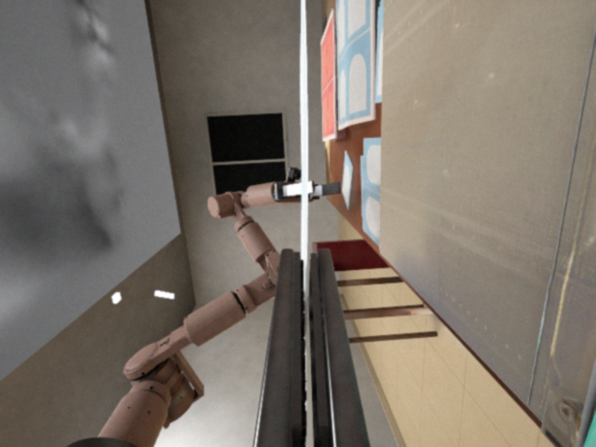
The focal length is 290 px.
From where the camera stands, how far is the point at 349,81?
1.942 feet

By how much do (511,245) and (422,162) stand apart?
0.420 feet

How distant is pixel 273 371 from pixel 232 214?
30.81 inches

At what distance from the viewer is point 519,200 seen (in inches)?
6.67

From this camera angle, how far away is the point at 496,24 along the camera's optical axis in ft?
0.58

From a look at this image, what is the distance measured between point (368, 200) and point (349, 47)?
30.2 cm

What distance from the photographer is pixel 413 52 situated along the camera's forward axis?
0.29 metres

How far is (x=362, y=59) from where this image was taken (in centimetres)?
53.4

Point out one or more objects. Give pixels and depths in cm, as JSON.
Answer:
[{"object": "rounded blue arch card", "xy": [347, 179], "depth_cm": 79.6}]

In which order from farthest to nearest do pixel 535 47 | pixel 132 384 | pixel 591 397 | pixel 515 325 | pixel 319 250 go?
pixel 132 384
pixel 515 325
pixel 535 47
pixel 591 397
pixel 319 250

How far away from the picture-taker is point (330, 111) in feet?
2.71

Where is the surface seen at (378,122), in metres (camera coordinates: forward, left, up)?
(0.524, -0.144, 0.180)

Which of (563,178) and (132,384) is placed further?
(132,384)

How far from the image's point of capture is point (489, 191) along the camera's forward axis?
0.19m

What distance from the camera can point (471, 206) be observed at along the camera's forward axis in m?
0.21

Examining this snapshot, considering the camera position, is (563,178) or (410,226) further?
(410,226)

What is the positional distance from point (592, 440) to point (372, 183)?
479 mm

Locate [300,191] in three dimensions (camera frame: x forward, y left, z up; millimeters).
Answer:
(626, -5, 68)
